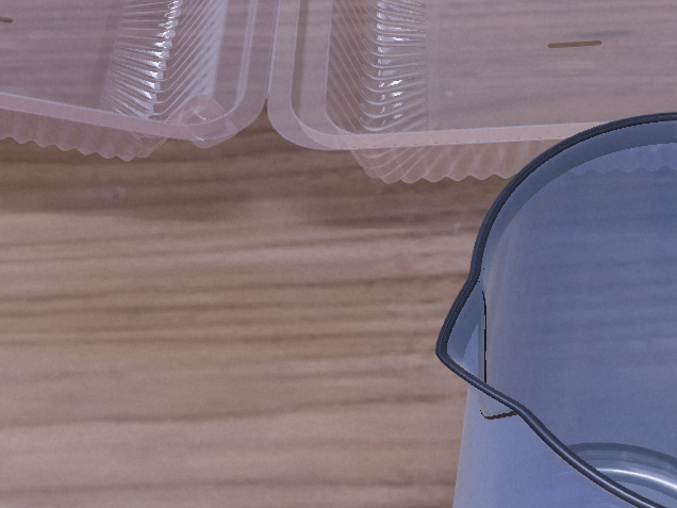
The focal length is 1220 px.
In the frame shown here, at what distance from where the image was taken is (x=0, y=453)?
256 millimetres

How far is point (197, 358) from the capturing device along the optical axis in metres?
0.272

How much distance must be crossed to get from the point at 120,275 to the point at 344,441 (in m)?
0.070

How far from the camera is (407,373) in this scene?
27.0cm

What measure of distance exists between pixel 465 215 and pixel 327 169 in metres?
0.038

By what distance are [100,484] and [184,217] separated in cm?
7.5

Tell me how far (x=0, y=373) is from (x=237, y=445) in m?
0.056

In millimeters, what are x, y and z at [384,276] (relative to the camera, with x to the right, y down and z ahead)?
(11, 5, 288)

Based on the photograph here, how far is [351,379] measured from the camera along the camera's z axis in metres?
0.268

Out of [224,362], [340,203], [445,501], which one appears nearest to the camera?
[445,501]

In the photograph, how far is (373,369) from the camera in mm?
270

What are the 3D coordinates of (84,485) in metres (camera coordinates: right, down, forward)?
(-0.052, 0.048, 0.251)

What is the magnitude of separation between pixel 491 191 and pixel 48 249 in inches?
4.31

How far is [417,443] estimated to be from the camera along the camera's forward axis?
0.845 feet

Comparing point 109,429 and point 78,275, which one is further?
point 78,275

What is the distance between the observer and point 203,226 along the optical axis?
29.8 cm

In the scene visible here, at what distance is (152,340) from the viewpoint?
0.275 metres

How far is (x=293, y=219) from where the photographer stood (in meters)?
0.300

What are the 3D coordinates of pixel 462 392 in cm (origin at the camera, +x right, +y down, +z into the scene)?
(2.7, 3.0, 26.6)

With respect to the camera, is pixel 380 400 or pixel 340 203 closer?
pixel 380 400

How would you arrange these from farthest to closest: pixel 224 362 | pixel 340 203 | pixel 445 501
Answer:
1. pixel 340 203
2. pixel 224 362
3. pixel 445 501

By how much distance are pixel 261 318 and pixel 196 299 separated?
1.6 centimetres

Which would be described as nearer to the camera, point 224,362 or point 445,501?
point 445,501
